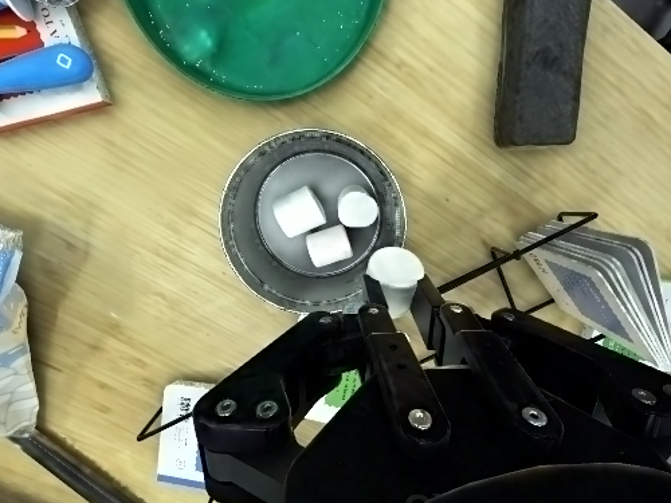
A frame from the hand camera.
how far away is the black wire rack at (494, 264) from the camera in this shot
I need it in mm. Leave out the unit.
241
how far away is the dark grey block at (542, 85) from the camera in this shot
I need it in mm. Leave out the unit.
237
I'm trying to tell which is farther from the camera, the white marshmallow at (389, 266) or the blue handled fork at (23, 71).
blue handled fork
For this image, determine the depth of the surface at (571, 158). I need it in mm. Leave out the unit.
276
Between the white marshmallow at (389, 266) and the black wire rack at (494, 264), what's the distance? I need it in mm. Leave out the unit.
119
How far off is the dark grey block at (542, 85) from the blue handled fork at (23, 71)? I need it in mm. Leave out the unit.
357
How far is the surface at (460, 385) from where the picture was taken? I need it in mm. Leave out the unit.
89
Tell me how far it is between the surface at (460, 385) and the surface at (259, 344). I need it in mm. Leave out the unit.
252
